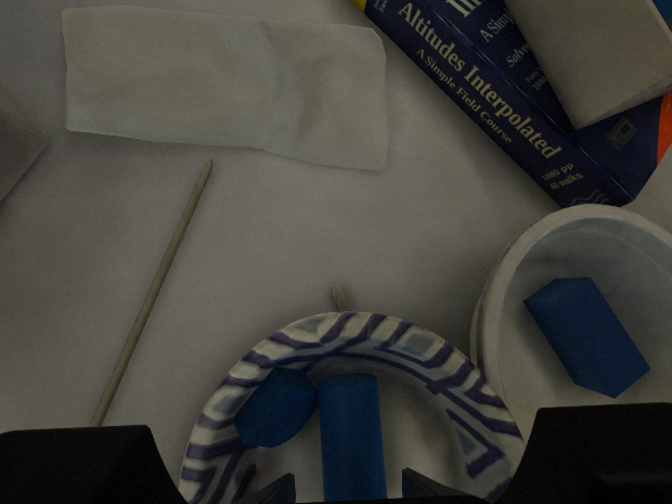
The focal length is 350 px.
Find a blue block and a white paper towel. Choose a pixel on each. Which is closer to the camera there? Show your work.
Blue block: pixel (354, 446), depth ≈ 15.4 cm
White paper towel: pixel (310, 92), depth ≈ 22.8 cm
Depths: 15.4 < 22.8
Closer to the camera: blue block
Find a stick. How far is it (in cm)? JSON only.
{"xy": [153, 291], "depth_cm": 18.6}
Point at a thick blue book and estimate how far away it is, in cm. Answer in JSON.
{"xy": [475, 36], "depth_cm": 22.0}
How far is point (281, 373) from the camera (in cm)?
16.1
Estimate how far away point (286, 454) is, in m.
0.181
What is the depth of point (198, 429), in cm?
15.3
